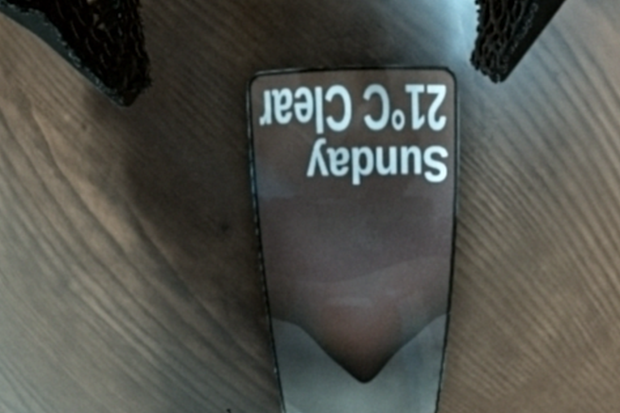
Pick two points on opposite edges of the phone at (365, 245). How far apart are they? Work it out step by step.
Physical size ~ 7.7 cm
Edge pixels: (258, 245), (454, 245)
Apparent size = 454 - 258 = 196 px
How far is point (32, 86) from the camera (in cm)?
13.3
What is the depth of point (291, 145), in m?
0.131
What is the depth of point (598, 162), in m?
0.135
